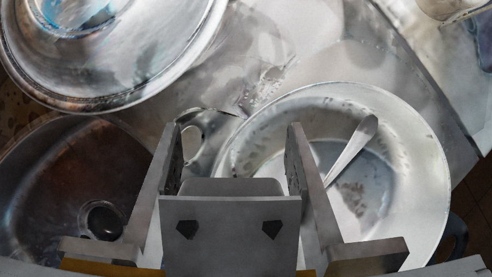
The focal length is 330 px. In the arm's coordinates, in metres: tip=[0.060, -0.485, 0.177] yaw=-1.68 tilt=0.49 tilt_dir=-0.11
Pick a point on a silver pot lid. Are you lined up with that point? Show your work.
Silver pot lid: pixel (90, 40)
Where the gripper would land: (235, 119)
Gap right in the image ~ -0.100 m
Gap up in the image ~ 0.062 m
Image right, in the arm's axes = (cos(yaw), sin(yaw)) = (cos(-1.68), sin(-1.68)) = (-0.109, -0.994)
Image up, in the arm's axes = (-sin(yaw), cos(yaw)) = (0.994, -0.109)
Move = gap right * image right + gap up * image up = -0.100 * (-0.109, -0.994) + 0.062 * (0.994, -0.109) = (0.073, 0.093) m
Goal = tip + move = (0.060, -0.485) + (0.073, 0.093) = (0.133, -0.392) m
Distance to move = sqrt(0.073**2 + 0.093**2) = 0.118 m
Lined up (within 0.02 m)? 0.118 >= 0.02, so no
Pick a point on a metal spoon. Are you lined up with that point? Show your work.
Metal spoon: pixel (370, 128)
Where the gripper would land: (235, 119)
Gap right in the image ~ 0.145 m
Gap up in the image ~ -0.016 m
Image right, in the arm's axes = (cos(yaw), sin(yaw)) = (cos(-1.68), sin(-1.68)) = (-0.109, -0.994)
Image up, in the arm's axes = (-sin(yaw), cos(yaw)) = (0.994, -0.109)
Move = gap right * image right + gap up * image up = 0.145 * (-0.109, -0.994) + (-0.016) * (0.994, -0.109) = (-0.032, -0.142) m
Goal = tip + move = (0.060, -0.485) + (-0.032, -0.142) = (0.028, -0.627) m
Distance to move = sqrt((-0.032)**2 + (-0.142)**2) = 0.146 m
Lined up (within 0.02 m)? 0.146 >= 0.02, so no
